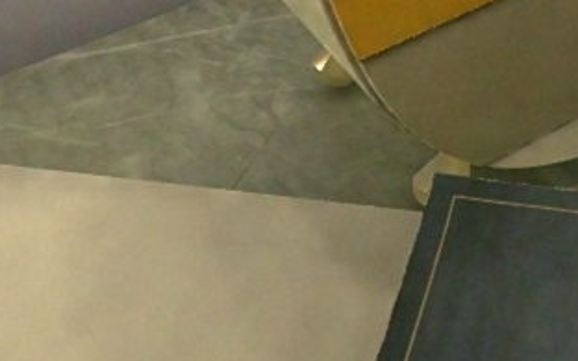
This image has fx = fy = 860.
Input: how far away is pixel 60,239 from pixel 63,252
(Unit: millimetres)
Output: 7 mm
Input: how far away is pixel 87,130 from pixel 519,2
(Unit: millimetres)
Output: 271 mm
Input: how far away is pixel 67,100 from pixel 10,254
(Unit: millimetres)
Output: 205 mm
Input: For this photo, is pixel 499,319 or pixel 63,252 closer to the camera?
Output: Pixel 499,319
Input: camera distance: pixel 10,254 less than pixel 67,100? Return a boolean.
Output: True
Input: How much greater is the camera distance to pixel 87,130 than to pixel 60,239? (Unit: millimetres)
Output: 165 mm
